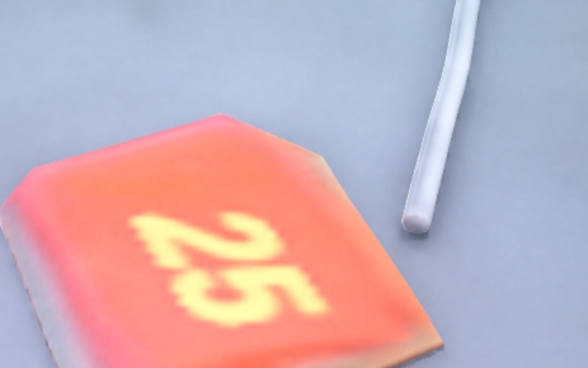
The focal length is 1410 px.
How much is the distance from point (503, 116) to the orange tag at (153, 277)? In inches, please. Looks like 3.1 in.
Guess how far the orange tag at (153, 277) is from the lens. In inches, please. Around 8.7 in.
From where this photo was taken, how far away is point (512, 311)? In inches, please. Close to 8.6 in.
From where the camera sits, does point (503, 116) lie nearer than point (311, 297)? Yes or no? No
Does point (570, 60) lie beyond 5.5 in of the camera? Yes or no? Yes
